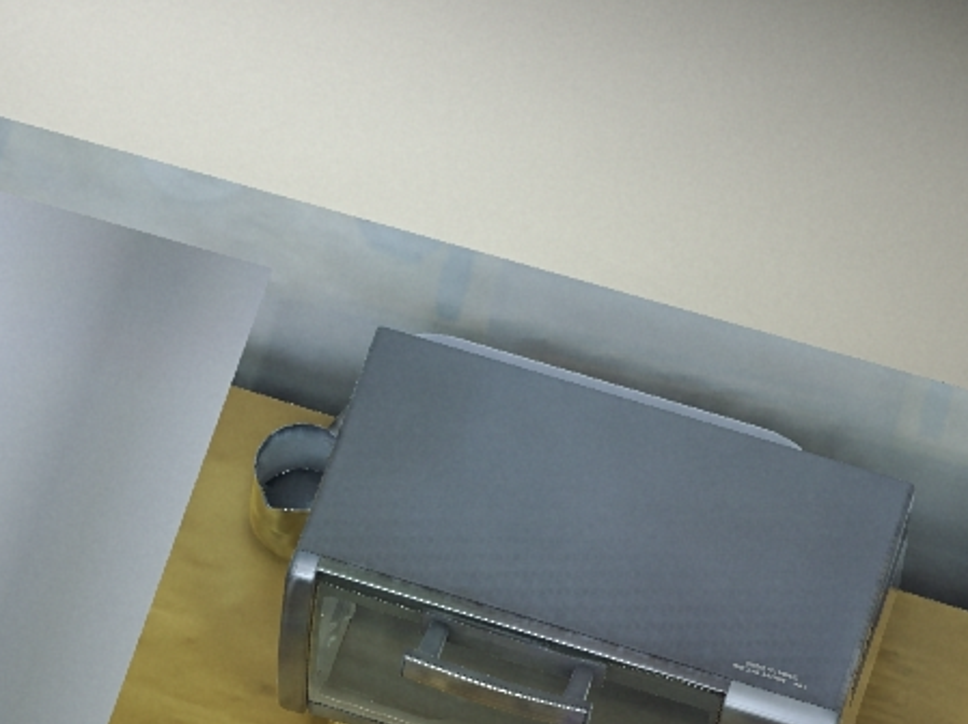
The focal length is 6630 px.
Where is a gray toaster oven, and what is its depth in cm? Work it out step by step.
Position in the image: (727, 628)
Edges: (312, 505), (870, 673)
Span in the image = √((870 − 312)² + (673 − 505)²) = 583 px
Actual span ≈ 39.4 cm
Distance from the camera = focal length × actual span ÷ span in the image = 6630 × 39.4 ÷ 583 = 448.1 cm
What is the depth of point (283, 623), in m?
4.522
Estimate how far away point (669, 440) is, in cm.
451.7
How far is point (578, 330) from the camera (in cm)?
467.2
